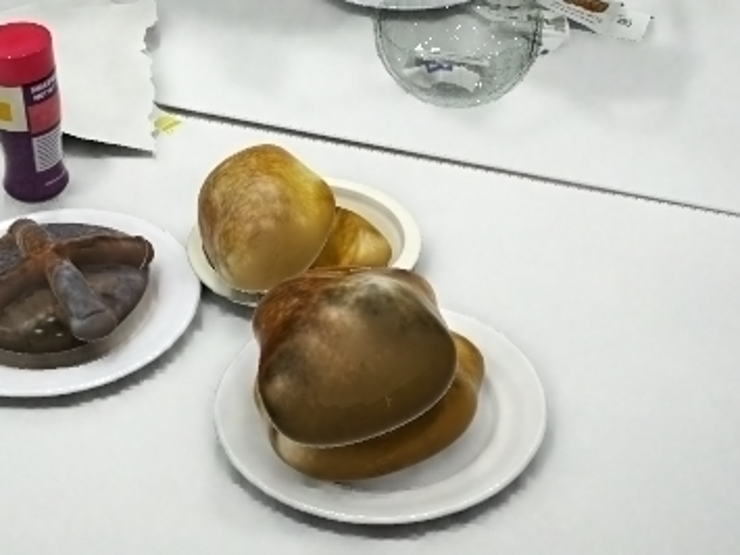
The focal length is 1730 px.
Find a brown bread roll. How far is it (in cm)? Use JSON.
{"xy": [342, 359], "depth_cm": 91.7}
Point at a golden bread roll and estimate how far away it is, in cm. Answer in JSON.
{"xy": [276, 215], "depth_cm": 105.4}
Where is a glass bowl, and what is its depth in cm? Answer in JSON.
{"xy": [417, 11], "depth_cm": 133.0}
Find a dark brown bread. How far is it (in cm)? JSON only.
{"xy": [63, 266], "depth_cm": 106.0}
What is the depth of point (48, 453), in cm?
99.2
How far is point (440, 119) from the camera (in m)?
1.26
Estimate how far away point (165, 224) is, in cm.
117.7
